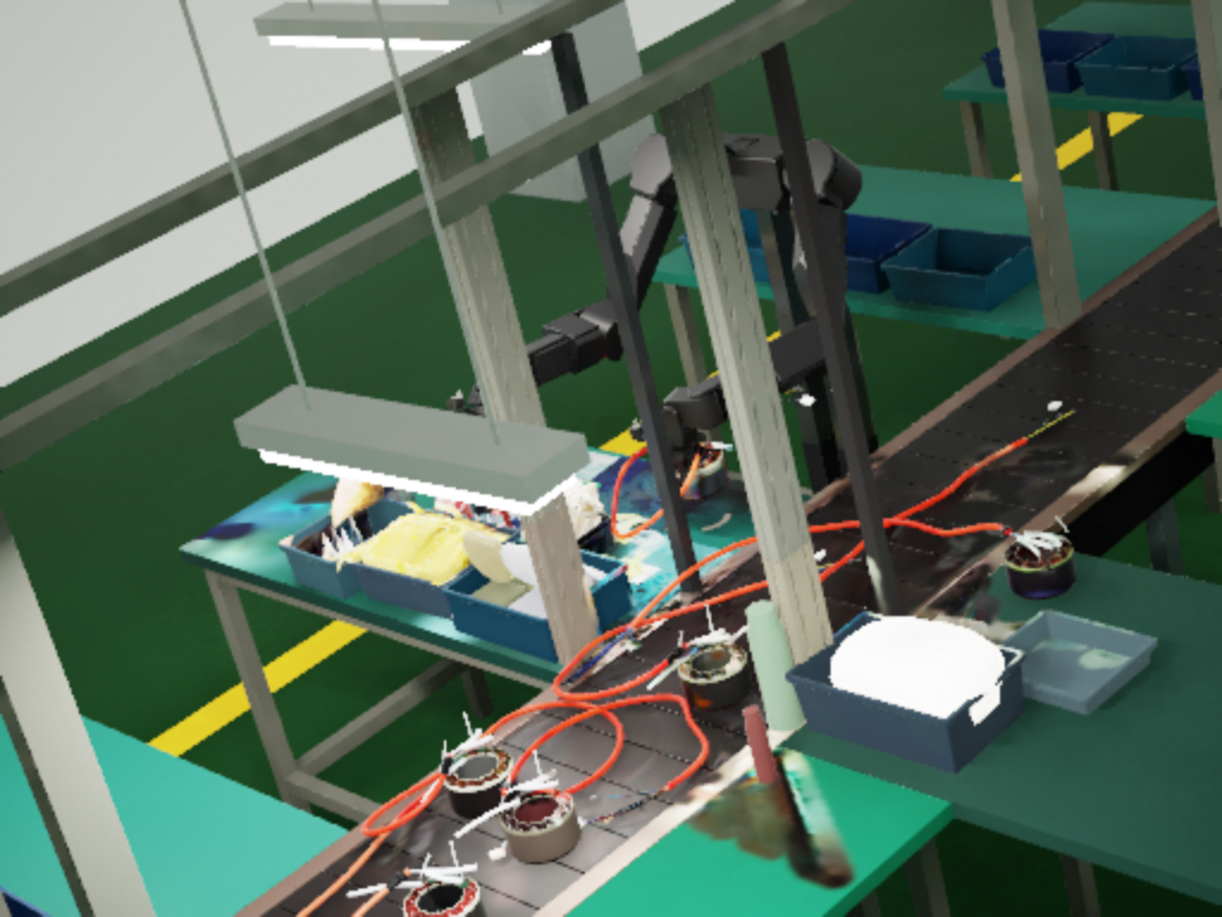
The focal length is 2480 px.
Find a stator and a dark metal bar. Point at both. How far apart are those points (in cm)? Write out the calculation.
Stator: at (707, 471), depth ≈ 474.5 cm
Dark metal bar: at (671, 509), depth ≈ 446.3 cm
Difference across the image ≈ 10.1 cm
Depth difference = 474.5 − 446.3 = 28.2 cm
Straight-line distance = √(difference across the image² + depth difference²) = √(10.1² + 28.2²) = 30.0 cm
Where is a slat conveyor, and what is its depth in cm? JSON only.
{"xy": [1163, 321], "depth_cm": 511.9}
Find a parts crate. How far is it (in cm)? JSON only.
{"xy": [924, 266], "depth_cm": 559.1}
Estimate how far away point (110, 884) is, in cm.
315.2
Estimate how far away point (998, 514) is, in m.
4.545
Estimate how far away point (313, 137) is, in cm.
376.4
